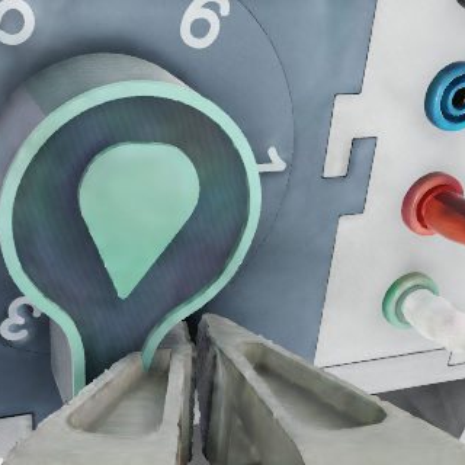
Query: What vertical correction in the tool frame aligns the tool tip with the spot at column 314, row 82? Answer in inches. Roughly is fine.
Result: 2 up
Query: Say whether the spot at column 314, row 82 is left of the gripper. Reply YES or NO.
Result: NO.
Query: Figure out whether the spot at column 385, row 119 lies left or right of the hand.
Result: right
